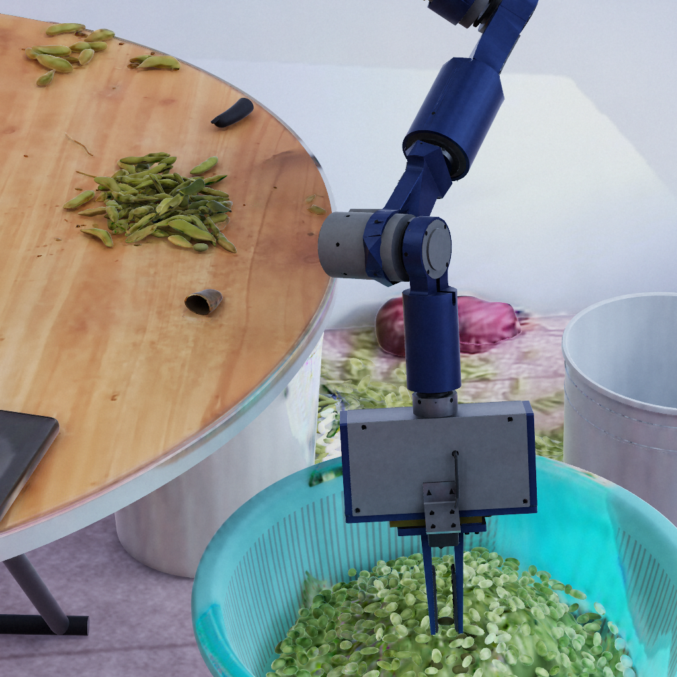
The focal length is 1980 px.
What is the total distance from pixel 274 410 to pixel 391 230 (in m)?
0.972

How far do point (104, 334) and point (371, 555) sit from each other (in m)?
0.325

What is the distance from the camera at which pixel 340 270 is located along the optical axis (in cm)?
158.2

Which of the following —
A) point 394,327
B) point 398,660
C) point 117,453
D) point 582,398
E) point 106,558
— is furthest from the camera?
point 394,327

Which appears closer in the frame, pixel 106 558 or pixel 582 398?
pixel 582 398

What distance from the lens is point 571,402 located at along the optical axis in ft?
8.247

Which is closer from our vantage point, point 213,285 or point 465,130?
point 465,130

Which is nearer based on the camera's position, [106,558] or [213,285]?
[213,285]

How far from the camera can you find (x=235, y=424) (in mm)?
1585

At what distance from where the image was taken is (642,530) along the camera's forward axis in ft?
5.585

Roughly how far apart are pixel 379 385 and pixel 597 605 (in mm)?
1302

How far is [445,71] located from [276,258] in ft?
0.849

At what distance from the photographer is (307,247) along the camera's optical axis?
5.997ft

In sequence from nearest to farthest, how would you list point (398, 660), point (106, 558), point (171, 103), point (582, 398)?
point (398, 660) → point (171, 103) → point (582, 398) → point (106, 558)

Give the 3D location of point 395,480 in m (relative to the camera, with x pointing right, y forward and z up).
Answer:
(0.046, 1.577, -0.113)

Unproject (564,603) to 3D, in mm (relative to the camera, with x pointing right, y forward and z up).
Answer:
(203, 1784, -238)

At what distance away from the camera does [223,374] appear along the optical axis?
163.0 centimetres

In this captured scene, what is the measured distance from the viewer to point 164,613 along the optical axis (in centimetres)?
254.2

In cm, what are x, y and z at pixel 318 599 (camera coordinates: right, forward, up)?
(-1.7, 173.4, -22.8)

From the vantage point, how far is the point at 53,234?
6.039ft

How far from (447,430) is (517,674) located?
0.767ft

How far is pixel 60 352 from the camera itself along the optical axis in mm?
1656

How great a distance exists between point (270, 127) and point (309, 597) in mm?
536
